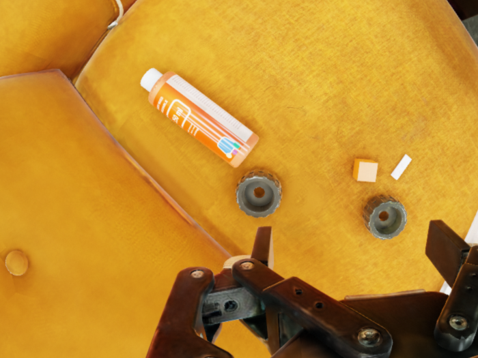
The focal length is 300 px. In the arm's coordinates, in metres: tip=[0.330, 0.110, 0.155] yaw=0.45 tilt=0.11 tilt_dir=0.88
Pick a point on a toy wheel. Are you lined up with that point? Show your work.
Toy wheel: pixel (248, 182)
Spot straight below the gripper: (297, 163)
Gap right in the image ~ -0.065 m
Gap up in the image ~ -0.017 m
Image right, in the arm's axes = (cos(yaw), sin(yaw)) = (cos(0.45), sin(0.45)) = (0.900, 0.435)
Image up, in the arm's axes = (-sin(yaw), cos(yaw)) = (-0.435, 0.900)
Move = gap right * image right + gap up * image up = -0.065 * (0.900, 0.435) + (-0.017) * (-0.435, 0.900) = (-0.051, -0.044) m
New position = tip + move = (0.330, 0.110) + (-0.051, -0.044) = (0.279, 0.066) m
Length of the move = sqrt((-0.051)**2 + (-0.044)**2) = 0.067 m
Lined up (within 0.02 m)? 0.067 >= 0.02, so no
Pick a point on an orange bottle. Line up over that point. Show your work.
Orange bottle: pixel (220, 129)
Spot straight below the gripper: (297, 163)
Gap right in the image ~ -0.093 m
Gap up in the image ~ 0.052 m
Image right, in the arm's axes = (cos(yaw), sin(yaw)) = (cos(0.45), sin(0.45)) = (0.900, 0.435)
Image up, in the arm's axes = (-sin(yaw), cos(yaw)) = (-0.435, 0.900)
Move = gap right * image right + gap up * image up = -0.093 * (0.900, 0.435) + 0.052 * (-0.435, 0.900) = (-0.106, 0.006) m
New position = tip + move = (0.330, 0.110) + (-0.106, 0.006) = (0.224, 0.116) m
Length of the move = sqrt((-0.106)**2 + 0.006**2) = 0.106 m
Lined up before the move (within 0.02 m)? 0.106 >= 0.02, so no
